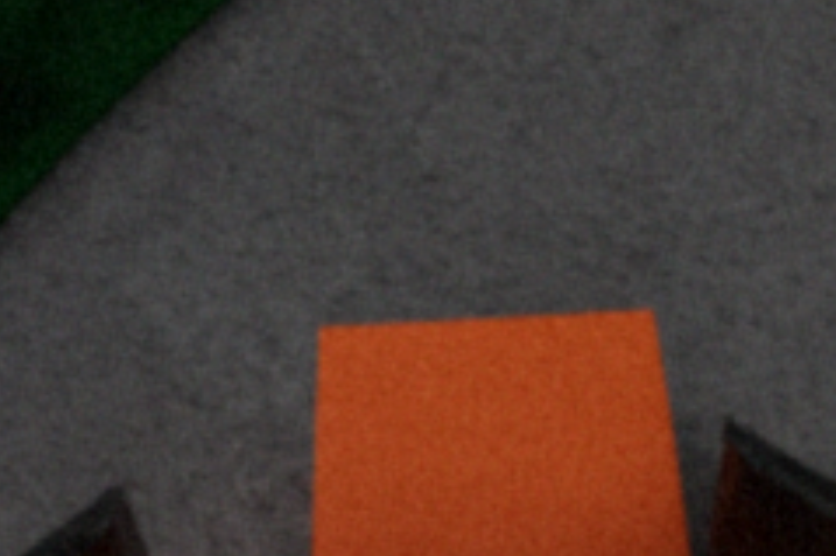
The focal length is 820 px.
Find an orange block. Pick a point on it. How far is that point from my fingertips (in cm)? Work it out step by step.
Where the fingertips would meet: pixel (434, 501), depth ≈ 12.1 cm
Orange block: pixel (519, 522), depth ≈ 12.2 cm
Ahead = object depth - fingertip depth = 12.2 - 12.1 = 0.1 cm
Right of the fingertips ≈ 1.3 cm
Down from the fingertips ≈ 0.4 cm
Total distance = sqrt(ahead^2 + right^2 + down^2) = sqrt(0.1^2 + 1.3^2 + 0.4^2) = 1.4 cm
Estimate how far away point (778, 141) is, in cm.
23.3
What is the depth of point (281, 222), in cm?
22.8
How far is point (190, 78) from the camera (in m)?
0.26
